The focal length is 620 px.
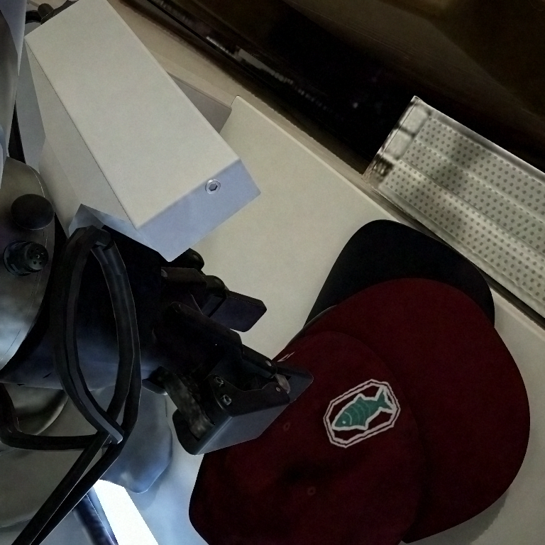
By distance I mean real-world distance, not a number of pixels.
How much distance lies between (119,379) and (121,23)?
133 millimetres

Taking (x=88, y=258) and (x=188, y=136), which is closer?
(x=188, y=136)

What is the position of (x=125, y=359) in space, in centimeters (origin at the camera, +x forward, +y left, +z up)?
(22.2, 5.3, -3.1)

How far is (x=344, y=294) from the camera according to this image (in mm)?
517

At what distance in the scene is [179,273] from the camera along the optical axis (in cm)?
30.9

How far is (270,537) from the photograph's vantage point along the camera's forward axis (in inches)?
16.36

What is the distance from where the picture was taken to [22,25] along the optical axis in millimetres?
127

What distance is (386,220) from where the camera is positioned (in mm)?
502

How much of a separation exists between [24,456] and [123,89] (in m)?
0.556

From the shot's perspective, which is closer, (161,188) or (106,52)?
(161,188)

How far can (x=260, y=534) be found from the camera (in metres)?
0.419

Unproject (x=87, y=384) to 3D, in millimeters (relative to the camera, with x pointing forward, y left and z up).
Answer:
(250, 75, -45)

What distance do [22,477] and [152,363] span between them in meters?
0.474

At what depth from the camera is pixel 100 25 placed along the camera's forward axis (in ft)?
0.782

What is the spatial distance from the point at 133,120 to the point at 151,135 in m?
0.012

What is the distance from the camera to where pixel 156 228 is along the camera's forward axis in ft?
0.585

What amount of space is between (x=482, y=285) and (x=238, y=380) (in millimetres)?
235

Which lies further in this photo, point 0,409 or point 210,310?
point 210,310

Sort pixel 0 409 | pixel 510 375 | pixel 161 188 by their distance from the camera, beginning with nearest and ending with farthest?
pixel 161 188, pixel 0 409, pixel 510 375

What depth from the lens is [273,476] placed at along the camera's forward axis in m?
0.431

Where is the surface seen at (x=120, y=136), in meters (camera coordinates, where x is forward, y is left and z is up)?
(0.198, 0.048, 0.043)

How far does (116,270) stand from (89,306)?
27mm

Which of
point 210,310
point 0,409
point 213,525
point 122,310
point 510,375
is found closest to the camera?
point 122,310
